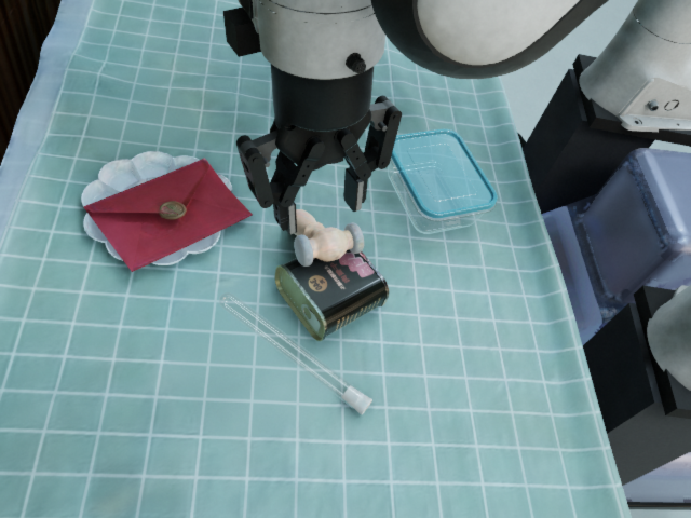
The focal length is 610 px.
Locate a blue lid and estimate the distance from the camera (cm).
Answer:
[436,166], 80.6 cm

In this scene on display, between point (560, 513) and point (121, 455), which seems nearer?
point (121, 455)

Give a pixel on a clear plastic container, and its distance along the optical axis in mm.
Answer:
[414, 210], 787 mm

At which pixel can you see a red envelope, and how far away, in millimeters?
(168, 217), 713 millimeters

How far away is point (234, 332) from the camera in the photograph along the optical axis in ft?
2.221

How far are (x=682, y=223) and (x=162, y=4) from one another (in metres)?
0.869

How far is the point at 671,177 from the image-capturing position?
3.034ft

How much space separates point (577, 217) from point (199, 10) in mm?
743

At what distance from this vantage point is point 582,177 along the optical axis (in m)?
1.128

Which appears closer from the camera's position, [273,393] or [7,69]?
[273,393]

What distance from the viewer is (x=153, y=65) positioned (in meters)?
0.905

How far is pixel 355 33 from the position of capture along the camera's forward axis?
38.5 centimetres

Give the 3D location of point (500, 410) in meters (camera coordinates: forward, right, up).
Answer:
(0.681, 0.173, -0.170)

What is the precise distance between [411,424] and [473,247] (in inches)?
10.48

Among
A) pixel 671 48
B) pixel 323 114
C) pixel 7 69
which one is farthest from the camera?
pixel 7 69

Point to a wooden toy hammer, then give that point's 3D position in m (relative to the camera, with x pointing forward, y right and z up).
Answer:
[333, 239], at (0.665, -0.014, 0.022)

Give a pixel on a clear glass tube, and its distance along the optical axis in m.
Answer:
[335,380], 0.644 m

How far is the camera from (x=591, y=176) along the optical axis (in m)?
1.124

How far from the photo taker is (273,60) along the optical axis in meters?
0.408

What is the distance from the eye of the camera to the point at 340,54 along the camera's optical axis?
0.391 meters

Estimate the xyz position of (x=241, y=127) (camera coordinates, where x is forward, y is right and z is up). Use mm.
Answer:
(860, -147, 185)

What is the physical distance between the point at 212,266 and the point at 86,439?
0.233 metres
